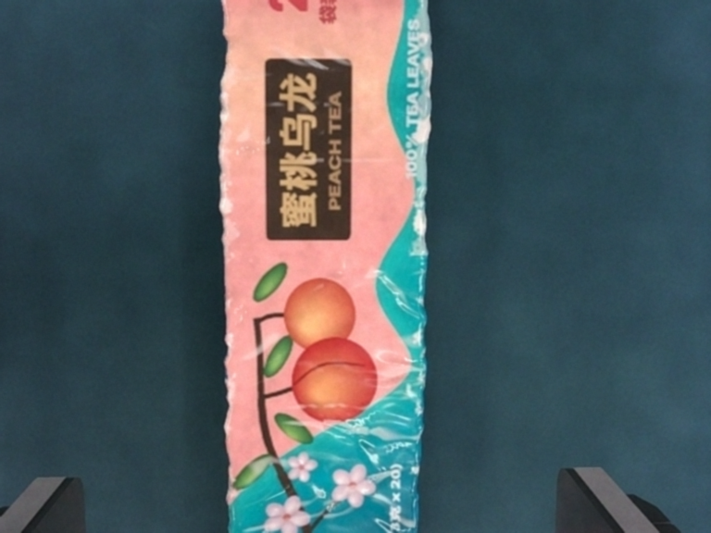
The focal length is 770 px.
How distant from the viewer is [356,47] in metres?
0.20

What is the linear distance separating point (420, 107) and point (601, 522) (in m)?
0.11

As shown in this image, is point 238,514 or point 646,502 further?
point 238,514

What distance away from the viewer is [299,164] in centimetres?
19.8

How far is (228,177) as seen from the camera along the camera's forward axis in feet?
0.65

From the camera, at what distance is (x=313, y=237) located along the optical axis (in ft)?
0.66

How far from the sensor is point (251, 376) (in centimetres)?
20.5

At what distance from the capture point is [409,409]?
210 millimetres

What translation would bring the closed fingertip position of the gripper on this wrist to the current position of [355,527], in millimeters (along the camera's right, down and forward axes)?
(6, 27, 69)

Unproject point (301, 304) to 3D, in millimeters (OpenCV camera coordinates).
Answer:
(-14, 10, 204)

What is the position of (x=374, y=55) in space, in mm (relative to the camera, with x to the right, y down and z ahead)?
(5, -53, 195)

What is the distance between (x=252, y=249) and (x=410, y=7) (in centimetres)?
7.3

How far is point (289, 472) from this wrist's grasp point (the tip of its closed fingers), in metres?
0.07

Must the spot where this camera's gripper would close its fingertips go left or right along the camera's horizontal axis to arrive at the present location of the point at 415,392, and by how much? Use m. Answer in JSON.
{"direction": "right", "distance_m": 0.022}

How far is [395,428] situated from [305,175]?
0.07m

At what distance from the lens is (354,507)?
0.21 metres

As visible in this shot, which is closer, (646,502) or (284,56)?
(646,502)

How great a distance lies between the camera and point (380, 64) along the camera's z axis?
195mm

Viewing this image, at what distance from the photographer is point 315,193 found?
200 millimetres

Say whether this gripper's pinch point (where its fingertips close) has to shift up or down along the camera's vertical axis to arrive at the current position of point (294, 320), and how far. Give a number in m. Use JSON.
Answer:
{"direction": "up", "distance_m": 0.031}

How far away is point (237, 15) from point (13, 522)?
5.12 inches

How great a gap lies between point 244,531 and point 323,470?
0.087ft

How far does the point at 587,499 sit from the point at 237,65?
0.13 meters

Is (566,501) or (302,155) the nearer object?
(566,501)

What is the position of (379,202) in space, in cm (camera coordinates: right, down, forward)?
(0.6, -1.7, 20.1)
